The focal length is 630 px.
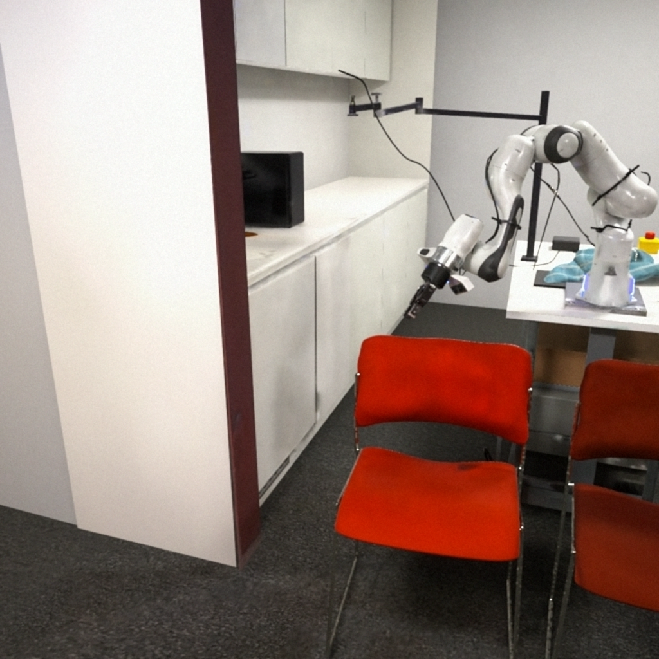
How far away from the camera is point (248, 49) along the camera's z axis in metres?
2.360

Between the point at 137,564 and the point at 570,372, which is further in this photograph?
the point at 570,372

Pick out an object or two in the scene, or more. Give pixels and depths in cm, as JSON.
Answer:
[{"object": "red chair", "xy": [432, 517], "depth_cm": 151.7}]

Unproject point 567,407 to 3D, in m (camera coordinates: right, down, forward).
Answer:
(0.834, 0.273, 2.220)

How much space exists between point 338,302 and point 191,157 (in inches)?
49.11

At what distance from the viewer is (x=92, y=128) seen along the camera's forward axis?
168.3cm

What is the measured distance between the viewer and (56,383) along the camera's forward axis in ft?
6.618

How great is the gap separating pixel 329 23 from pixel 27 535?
102.93 inches

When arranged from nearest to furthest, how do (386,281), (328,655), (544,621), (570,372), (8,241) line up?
(328,655) → (544,621) → (8,241) → (570,372) → (386,281)

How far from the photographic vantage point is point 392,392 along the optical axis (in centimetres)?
180.2

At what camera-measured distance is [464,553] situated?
1412 millimetres

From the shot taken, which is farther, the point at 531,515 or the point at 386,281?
the point at 386,281

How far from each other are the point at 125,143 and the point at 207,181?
0.832 feet

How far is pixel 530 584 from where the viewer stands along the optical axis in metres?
1.936

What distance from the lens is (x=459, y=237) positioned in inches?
70.86

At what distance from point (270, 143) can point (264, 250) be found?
125.1cm

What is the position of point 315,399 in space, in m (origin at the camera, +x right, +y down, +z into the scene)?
(-0.060, 0.287, 2.614)

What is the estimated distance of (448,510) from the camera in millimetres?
1545
